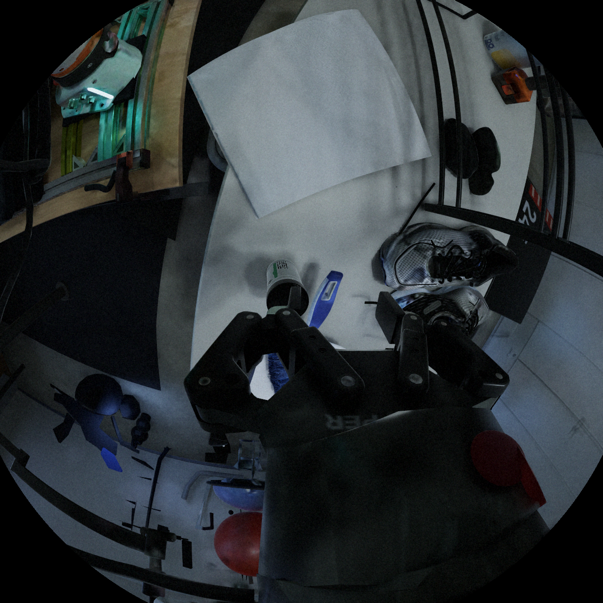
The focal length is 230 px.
Which is nearer to the camera, would you say: the grey shoe at [406, 270] or the white paper at [291, 104]?
the white paper
Which is nearer to the camera, would you say: the black rounded lumps at [479, 181] or the black stand at [539, 236]?
the black stand
Which is nearer to the camera, would you say: the spot at [341, 173] or the spot at [108, 209]?
the spot at [341, 173]
Which is nearer to the camera, would you say: the spot at [166, 339] or the spot at [464, 247]?
the spot at [464, 247]
